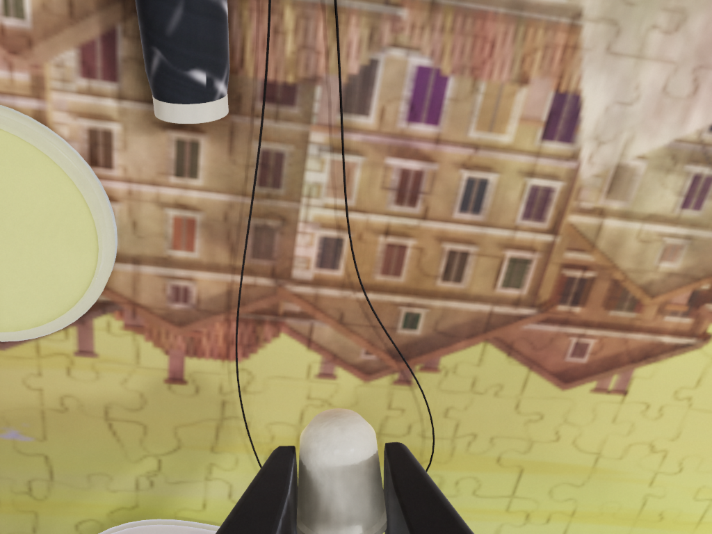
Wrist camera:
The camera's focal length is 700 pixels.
how far should the hand go to the side and up or down to be in front of the black thread spool
A: left: 2.0cm, up: 6.7cm
B: right: 2.0cm, down: 6.7cm
C: right: 2.0cm, up: 6.7cm
D: left: 2.0cm, down: 6.7cm
-> A: left: 2.0cm, up: 6.7cm
What is the projected distance from the fingertips to the black thread spool along the approach direction?
-> 1.9cm
